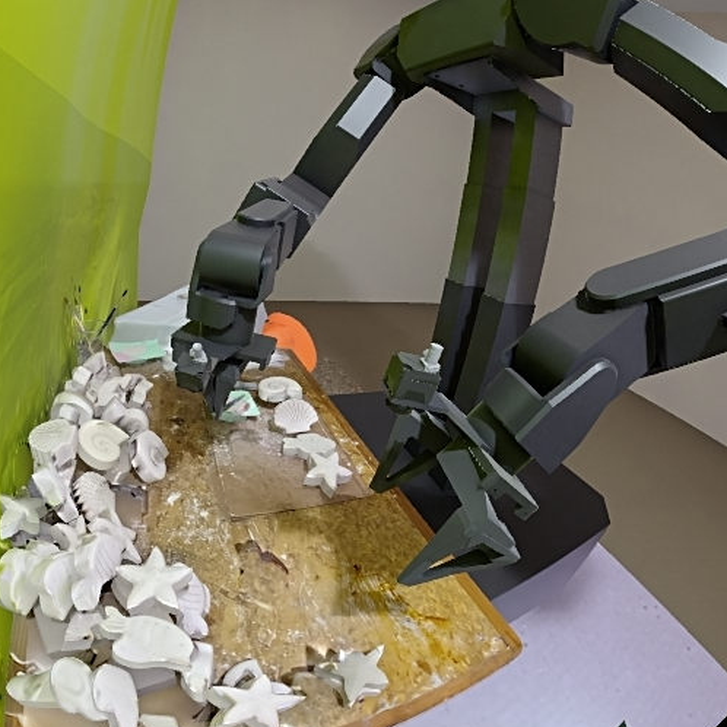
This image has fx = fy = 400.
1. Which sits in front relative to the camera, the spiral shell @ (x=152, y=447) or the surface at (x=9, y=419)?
The nearer one is the surface at (x=9, y=419).
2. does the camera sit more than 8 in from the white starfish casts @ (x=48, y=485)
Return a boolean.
true
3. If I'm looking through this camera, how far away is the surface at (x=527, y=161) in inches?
The camera is 19.0 in from the surface at (x=527, y=161).
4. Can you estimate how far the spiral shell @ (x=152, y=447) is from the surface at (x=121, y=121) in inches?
Looks like 29.6 in.
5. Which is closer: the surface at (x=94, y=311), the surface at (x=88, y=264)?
Should be the surface at (x=88, y=264).
